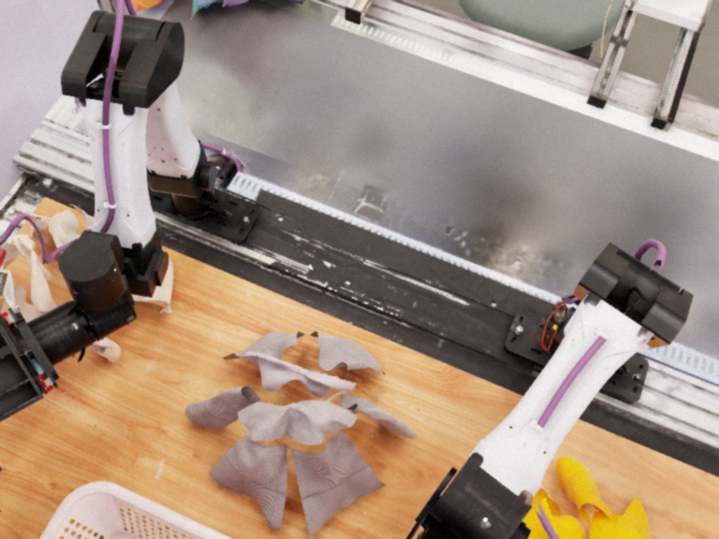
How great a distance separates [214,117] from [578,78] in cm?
64.0

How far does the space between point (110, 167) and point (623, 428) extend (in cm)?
76.1

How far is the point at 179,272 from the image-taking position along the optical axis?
114.3 cm

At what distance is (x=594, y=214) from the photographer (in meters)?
1.216

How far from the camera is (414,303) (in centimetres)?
113.3

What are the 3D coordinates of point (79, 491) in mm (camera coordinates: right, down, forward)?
(-325, 257, 885)

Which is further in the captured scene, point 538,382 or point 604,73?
point 604,73

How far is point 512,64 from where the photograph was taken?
53.70 inches

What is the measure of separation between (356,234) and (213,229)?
0.217 metres

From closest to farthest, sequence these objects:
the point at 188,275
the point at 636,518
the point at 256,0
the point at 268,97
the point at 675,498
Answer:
the point at 636,518
the point at 675,498
the point at 188,275
the point at 268,97
the point at 256,0

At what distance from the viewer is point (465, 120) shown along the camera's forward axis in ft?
4.249

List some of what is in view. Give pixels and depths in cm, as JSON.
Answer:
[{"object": "grey hat", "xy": [262, 478], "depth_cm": 93.7}, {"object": "yellow hat", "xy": [573, 476], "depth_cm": 95.2}]

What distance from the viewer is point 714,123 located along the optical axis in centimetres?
132.9

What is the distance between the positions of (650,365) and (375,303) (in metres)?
0.406

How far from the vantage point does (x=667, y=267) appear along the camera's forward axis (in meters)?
1.176

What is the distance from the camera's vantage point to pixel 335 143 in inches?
49.65

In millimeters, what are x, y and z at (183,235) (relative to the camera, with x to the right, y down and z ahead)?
(-274, -53, 1187)

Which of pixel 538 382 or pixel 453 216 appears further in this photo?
pixel 453 216
